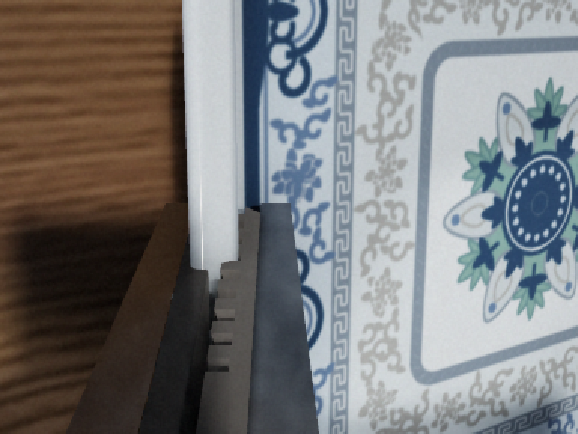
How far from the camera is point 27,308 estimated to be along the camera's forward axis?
5.55 inches

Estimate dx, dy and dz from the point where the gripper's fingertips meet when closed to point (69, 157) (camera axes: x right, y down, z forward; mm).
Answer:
(-30, -15, 39)

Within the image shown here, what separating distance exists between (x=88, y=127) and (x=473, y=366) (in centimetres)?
7.9

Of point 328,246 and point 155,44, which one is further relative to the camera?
point 155,44

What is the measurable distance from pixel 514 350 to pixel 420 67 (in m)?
0.057

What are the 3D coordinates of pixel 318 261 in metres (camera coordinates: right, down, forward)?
(0.004, 0.006, 0.117)

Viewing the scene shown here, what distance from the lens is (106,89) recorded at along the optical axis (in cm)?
14.0

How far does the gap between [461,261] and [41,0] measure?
3.17 inches

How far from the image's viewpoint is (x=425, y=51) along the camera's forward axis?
11.9 centimetres

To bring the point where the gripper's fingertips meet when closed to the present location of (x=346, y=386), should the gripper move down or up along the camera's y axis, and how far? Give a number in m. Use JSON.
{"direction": "down", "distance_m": 0.022}

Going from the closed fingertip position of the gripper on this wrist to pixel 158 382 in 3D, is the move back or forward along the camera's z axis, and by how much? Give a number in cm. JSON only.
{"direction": "back", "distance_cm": 3.4}

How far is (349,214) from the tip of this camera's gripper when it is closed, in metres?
0.024

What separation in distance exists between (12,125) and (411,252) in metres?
0.068

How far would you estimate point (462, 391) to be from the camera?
0.140m

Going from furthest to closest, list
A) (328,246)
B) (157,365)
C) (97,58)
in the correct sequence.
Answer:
(97,58), (328,246), (157,365)

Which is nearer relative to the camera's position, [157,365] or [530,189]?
[157,365]

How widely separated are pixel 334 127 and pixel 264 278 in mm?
37

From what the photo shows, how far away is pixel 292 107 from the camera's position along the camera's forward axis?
4.27 inches

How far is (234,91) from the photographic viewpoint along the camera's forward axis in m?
0.082

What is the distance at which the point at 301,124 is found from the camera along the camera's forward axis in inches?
4.33

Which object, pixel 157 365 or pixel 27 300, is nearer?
pixel 157 365

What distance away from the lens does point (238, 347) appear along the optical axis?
0.071 m

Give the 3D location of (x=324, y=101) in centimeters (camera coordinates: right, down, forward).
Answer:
(0.5, -1.6, 11.1)

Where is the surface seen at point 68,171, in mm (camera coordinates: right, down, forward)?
(-38, -8, 140)

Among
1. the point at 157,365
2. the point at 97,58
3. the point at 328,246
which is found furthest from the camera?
the point at 97,58

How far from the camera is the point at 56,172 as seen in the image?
13.9 cm

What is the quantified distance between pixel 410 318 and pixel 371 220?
19 millimetres
